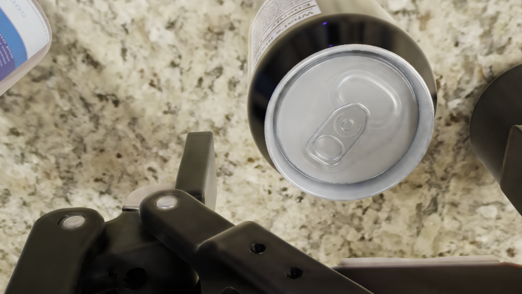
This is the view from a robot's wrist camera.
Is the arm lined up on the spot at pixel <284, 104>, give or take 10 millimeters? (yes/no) No
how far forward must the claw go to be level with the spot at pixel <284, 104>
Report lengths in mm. 6
